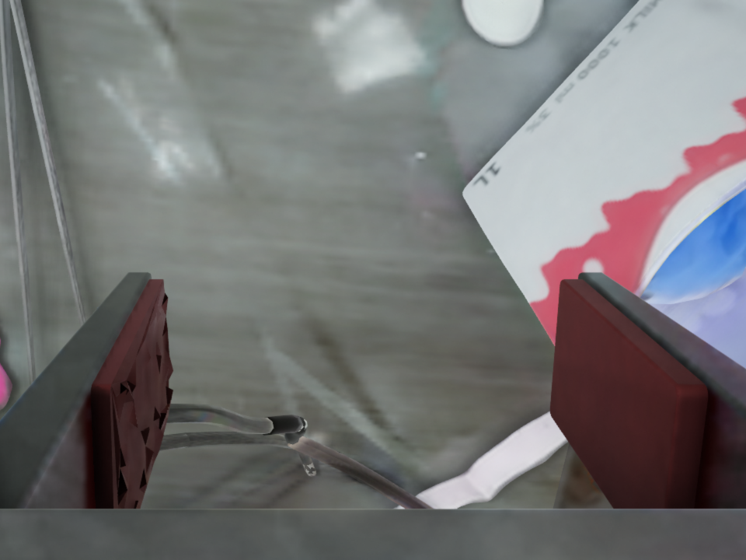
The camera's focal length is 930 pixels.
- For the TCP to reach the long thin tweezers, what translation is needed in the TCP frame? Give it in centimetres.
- 8 cm left, 3 cm up, 12 cm forward
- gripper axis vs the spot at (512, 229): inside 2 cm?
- no
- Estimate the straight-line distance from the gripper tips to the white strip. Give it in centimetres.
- around 18 cm
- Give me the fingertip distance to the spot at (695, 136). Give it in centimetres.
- around 9 cm
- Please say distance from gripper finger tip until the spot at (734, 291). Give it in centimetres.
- around 16 cm
